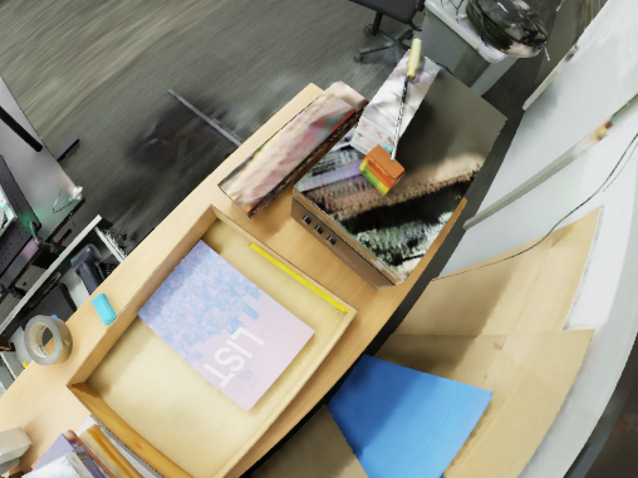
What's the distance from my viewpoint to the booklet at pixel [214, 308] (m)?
About 0.632 meters.
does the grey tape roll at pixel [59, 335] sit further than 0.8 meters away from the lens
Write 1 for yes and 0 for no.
0
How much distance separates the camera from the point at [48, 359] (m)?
About 0.529 meters.
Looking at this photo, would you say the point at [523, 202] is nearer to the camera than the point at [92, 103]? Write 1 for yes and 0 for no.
1
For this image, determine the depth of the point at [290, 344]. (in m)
About 0.633 meters.
